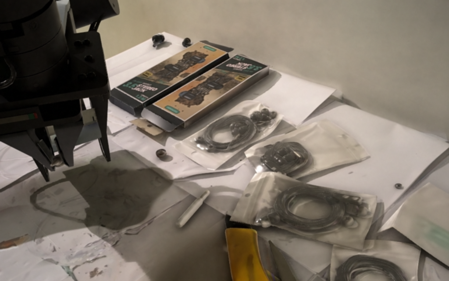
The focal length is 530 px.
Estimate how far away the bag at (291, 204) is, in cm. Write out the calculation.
Real size ≈ 14.1 cm
Opposite edges: (242, 193), (371, 223)
Size in pixels = √((371 - 242)² + (223 - 193)²) = 132 px
Distance from the camera = focal length × real size / size in pixels = 530 × 14.1 / 132 = 56.6 cm
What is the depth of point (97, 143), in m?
0.714
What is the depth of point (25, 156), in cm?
70.2
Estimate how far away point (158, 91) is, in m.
0.781
